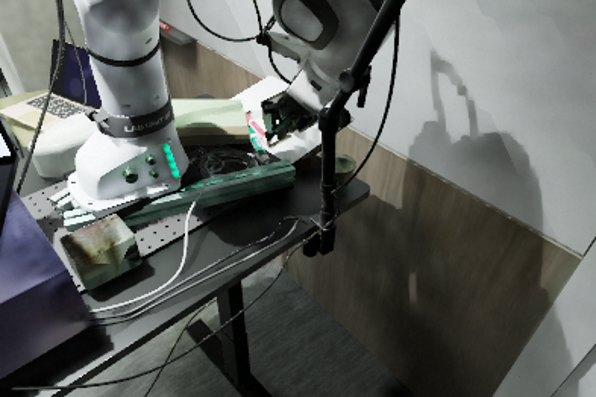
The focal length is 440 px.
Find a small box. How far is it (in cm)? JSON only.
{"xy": [100, 264], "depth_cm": 66.8}
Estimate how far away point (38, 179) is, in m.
0.925
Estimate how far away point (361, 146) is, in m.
1.252
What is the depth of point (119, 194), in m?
0.775
